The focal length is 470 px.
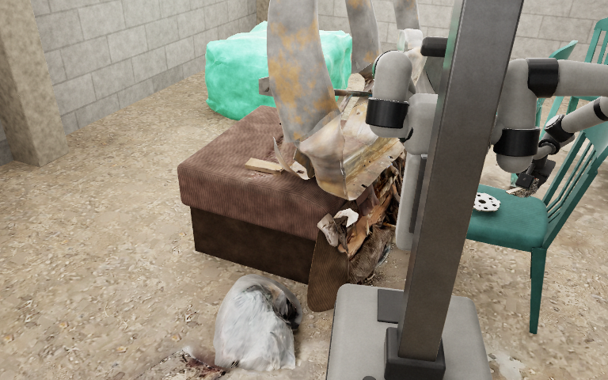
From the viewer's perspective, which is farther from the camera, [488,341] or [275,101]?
[488,341]

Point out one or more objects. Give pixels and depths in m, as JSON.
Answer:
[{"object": "green seat", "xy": [508, 224], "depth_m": 1.656}, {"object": "pale wooden slat", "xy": [253, 165], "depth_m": 1.851}, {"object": "metal hub plate", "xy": [480, 204], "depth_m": 1.713}, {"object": "rusty metal wreckage", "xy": [313, 93], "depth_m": 1.383}]

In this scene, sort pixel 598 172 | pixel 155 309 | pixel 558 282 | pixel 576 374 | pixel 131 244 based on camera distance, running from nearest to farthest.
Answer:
pixel 576 374 < pixel 155 309 < pixel 558 282 < pixel 131 244 < pixel 598 172

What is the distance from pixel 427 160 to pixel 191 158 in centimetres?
113.2

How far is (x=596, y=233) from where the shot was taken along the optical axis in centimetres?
231.4

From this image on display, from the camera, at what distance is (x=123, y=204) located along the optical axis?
95.69 inches

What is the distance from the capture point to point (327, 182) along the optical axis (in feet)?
5.246

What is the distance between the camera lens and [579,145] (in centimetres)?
165.8

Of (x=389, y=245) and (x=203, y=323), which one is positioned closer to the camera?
(x=203, y=323)

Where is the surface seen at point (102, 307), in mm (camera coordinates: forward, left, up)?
(1814, 773, -451)

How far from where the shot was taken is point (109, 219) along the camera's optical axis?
2.313 meters

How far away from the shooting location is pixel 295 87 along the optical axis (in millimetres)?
1397

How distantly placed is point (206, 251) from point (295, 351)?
2.203 ft

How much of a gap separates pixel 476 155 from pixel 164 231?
1.655m

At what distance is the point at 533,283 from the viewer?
1648mm

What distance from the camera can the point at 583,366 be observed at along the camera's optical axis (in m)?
1.629

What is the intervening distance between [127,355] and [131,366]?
5.2 cm

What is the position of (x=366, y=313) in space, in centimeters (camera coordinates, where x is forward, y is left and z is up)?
(154.2, -20.5, -40.1)
